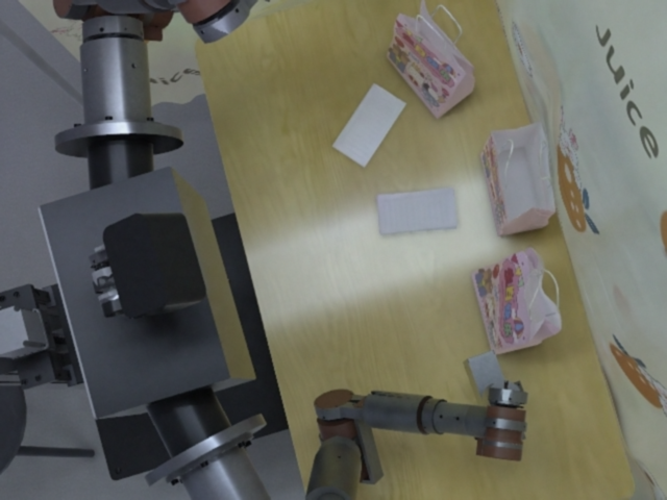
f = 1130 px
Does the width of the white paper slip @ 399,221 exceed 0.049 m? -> yes
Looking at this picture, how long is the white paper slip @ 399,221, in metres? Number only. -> 0.14
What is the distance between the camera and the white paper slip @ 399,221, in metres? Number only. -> 2.00
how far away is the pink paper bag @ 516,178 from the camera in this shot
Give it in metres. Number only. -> 2.00
